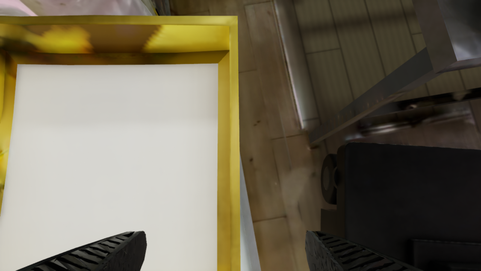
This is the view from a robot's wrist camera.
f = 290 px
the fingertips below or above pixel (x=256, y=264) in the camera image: Above
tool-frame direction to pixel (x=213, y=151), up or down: Down
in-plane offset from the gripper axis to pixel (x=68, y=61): Left: 181mm, up: 77mm
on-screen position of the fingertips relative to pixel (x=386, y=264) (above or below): Above
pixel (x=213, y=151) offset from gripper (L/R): Left: 22mm
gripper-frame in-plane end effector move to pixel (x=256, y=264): Right: 22mm, down: 126mm
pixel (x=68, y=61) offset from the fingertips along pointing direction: 217mm
